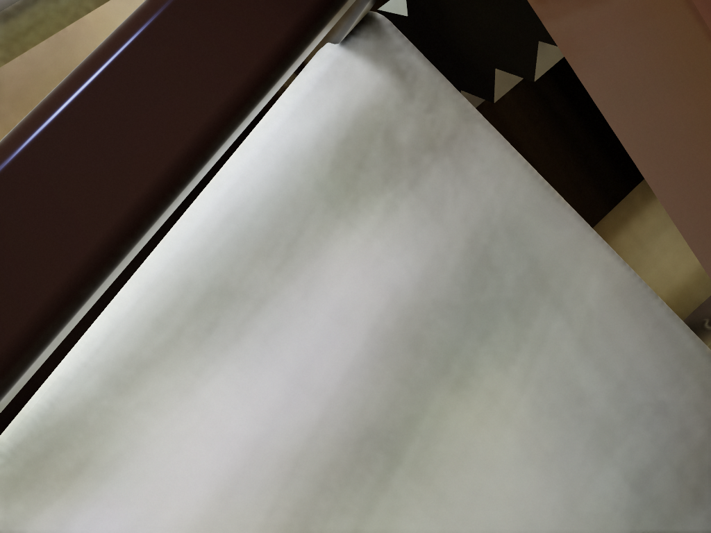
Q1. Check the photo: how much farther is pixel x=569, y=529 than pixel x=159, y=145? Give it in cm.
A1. approximately 33.8 centimeters

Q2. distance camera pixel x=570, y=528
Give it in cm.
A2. approximately 49.6 centimeters

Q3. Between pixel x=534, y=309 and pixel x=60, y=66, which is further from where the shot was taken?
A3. pixel x=60, y=66

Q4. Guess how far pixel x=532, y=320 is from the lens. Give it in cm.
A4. approximately 48.9 centimeters

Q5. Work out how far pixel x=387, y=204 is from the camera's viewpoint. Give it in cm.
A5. approximately 46.1 centimeters

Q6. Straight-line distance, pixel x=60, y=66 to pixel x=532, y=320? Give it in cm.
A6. approximately 63.7 centimeters

